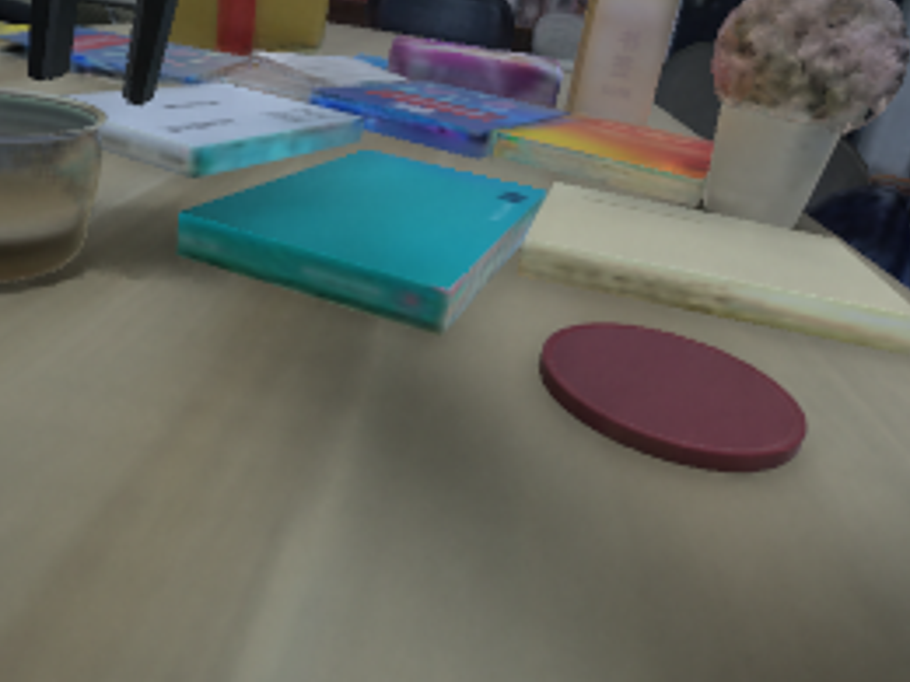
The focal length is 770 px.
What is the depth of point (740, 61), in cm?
51.4
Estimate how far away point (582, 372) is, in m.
0.272
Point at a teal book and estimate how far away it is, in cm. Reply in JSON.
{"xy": [446, 243], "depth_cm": 34.2}
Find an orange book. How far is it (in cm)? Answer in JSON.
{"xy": [687, 180], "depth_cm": 57.6}
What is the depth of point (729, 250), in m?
0.405
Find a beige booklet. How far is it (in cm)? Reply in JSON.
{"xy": [642, 260], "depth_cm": 36.4}
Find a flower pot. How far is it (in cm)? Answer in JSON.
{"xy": [841, 68], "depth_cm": 47.9}
